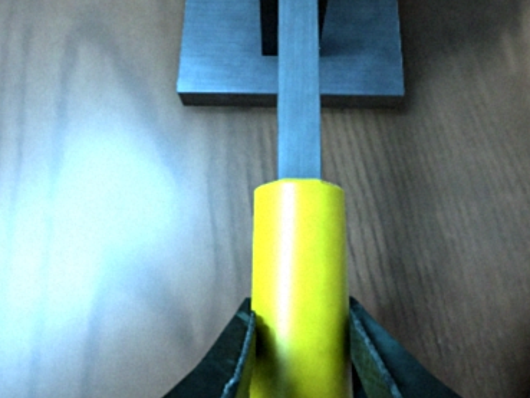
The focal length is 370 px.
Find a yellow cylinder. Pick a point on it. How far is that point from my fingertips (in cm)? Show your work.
Where the fingertips would meet: at (297, 317), depth ≈ 9.6 cm
Yellow cylinder: at (289, 349), depth ≈ 7.6 cm
Ahead = object depth - fingertip depth = 7.6 - 9.6 = -2.0 cm
Right of the fingertips ≈ -0.3 cm
Down from the fingertips ≈ 0.1 cm
Straight-line distance = √(ahead² + right² + down²) = √((-2.0)² + (-0.3)² + 0.1²) = 2.0 cm
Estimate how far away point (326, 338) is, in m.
0.08
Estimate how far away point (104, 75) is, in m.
0.20
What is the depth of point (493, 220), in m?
0.17
